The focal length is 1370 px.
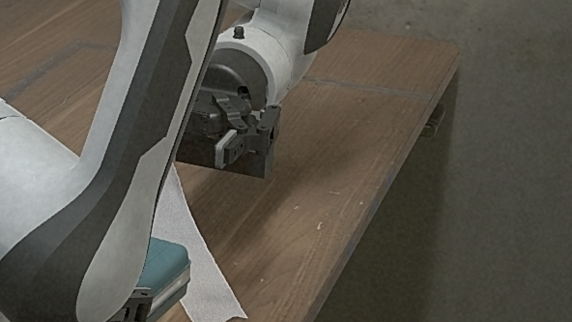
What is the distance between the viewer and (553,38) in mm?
1893

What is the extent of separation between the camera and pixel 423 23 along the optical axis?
193.8 cm

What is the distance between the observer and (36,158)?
776mm

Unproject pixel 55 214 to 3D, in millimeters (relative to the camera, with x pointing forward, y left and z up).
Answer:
(749, 126, -29)

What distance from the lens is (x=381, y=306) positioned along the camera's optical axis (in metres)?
2.126

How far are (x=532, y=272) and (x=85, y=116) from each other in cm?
75.5

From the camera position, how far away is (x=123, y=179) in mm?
751

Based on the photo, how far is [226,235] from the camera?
1.364 meters

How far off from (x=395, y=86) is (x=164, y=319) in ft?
2.143

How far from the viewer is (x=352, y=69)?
181.8 centimetres

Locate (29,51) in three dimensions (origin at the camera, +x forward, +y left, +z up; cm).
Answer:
(181.0, 34.2, 14.5)

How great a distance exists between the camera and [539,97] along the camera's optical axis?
6.332 ft

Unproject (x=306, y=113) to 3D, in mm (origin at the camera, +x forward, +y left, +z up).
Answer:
(1667, -25, 57)

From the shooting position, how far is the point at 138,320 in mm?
1006
